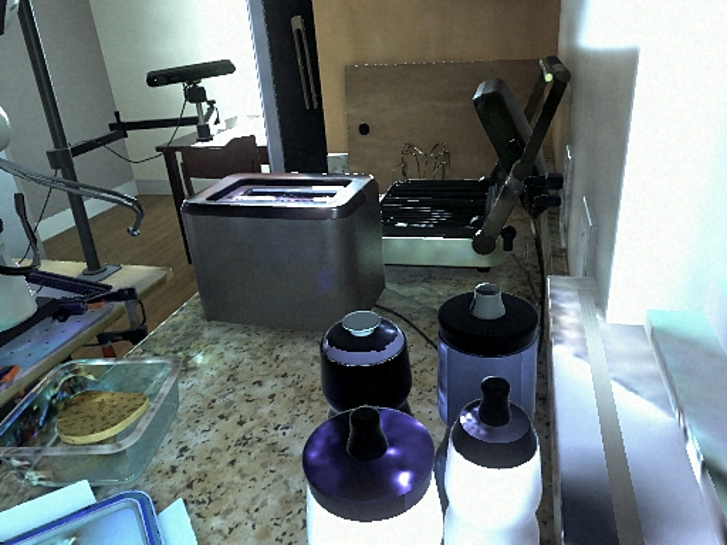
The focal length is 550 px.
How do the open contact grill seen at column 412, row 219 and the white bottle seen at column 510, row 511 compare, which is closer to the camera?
white bottle
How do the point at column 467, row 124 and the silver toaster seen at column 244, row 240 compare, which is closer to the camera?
silver toaster seen at column 244, row 240
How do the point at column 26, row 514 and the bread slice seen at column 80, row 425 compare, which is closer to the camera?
point at column 26, row 514
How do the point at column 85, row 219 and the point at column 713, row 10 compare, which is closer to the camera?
point at column 713, row 10
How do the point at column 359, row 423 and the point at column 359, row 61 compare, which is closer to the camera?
point at column 359, row 423
